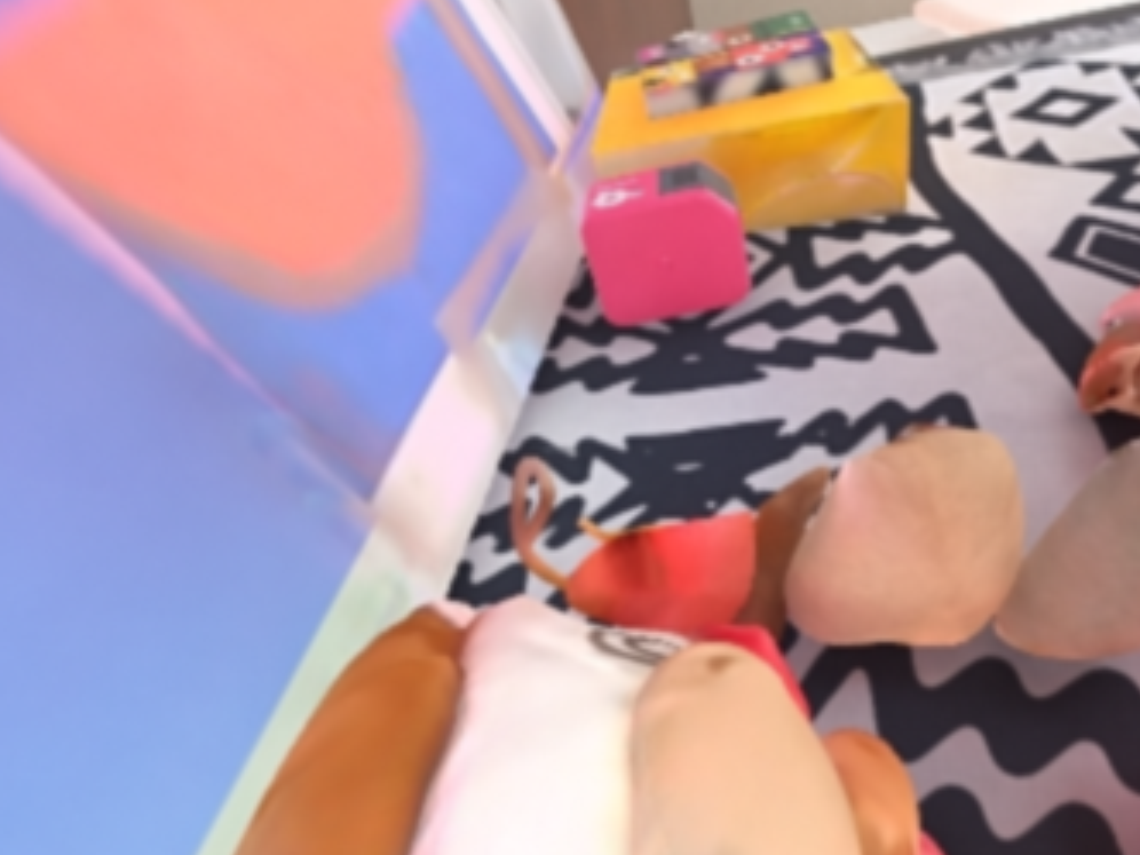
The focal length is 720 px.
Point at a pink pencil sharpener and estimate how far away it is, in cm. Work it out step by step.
Position in the image: (698, 262)
Opposite edges: (587, 260), (741, 225)
Size in the image = √((741 - 587)² + (260 - 225)²) = 158 px
Real size ≈ 7.6 cm
Distance = focal length × real size / size in the image = 720 × 7.6 / 158 = 34.6 cm
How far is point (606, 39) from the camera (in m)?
1.057
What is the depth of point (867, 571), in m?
0.172
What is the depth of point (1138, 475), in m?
0.145
